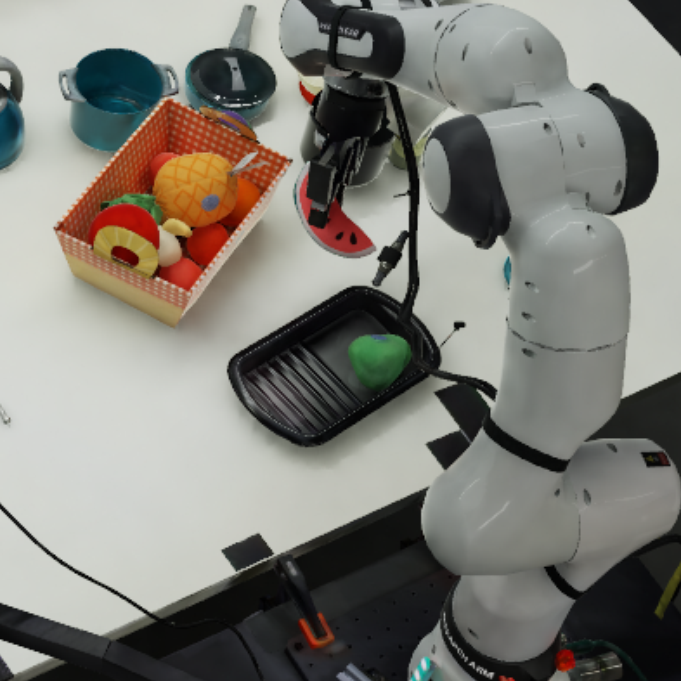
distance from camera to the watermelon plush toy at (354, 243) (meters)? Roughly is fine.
2.6 m
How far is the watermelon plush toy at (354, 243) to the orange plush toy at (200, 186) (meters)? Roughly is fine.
0.2 m
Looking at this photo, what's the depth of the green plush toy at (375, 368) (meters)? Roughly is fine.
2.5 m
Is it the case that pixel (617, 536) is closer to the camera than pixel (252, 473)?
yes
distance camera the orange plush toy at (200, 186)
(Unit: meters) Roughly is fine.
2.6 m
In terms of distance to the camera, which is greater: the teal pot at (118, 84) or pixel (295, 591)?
the teal pot at (118, 84)
